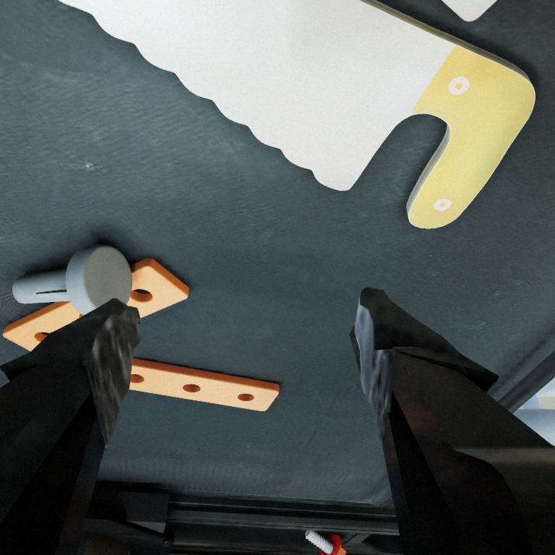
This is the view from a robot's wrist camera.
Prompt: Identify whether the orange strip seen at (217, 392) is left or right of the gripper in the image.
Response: left

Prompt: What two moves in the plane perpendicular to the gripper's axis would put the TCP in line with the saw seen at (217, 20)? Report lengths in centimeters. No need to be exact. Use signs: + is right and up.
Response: -1, +6

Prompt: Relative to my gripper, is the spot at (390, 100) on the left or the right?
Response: right

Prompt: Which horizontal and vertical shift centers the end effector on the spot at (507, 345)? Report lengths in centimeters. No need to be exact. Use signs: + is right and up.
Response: +14, -13

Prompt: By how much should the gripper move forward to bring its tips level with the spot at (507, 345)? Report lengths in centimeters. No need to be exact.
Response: 15

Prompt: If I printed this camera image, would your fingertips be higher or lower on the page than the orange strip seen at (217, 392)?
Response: higher

